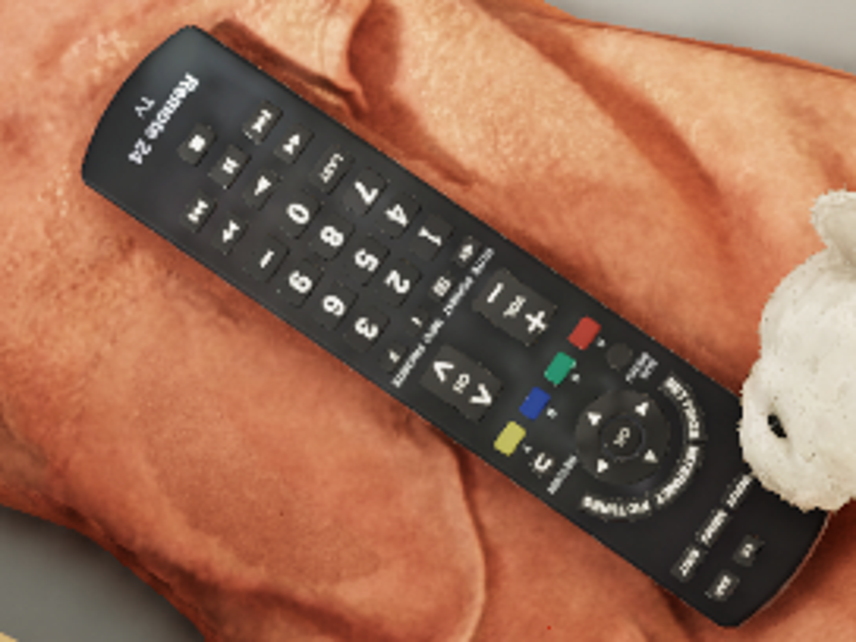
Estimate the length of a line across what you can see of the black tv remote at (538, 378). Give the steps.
Actual size ≈ 21.6 cm
Opposite edges: (119, 87), (805, 564)
Size in the image = √((805 − 119)² + (564 − 87)²) = 836 px
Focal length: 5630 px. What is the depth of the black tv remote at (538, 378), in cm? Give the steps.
Depth = focal length × actual size / size in the image = 5630 × 21.6 / 836 = 145.5 cm
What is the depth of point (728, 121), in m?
1.441
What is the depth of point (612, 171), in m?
1.428
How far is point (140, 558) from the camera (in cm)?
142.5
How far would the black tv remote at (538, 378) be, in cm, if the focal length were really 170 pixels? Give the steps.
Depth = focal length × actual size / size in the image = 170 × 21.6 / 836 = 4.4 cm
